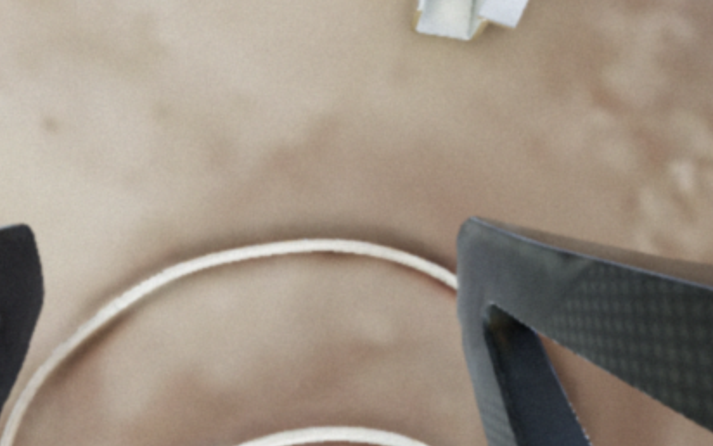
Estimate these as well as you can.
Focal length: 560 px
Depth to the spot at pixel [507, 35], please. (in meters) It's 0.222 m away.
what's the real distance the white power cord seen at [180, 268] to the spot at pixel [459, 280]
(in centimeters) I get 12.5 cm.
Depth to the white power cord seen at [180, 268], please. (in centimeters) Estimated at 18.9 cm.
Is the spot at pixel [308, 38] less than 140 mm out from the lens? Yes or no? no
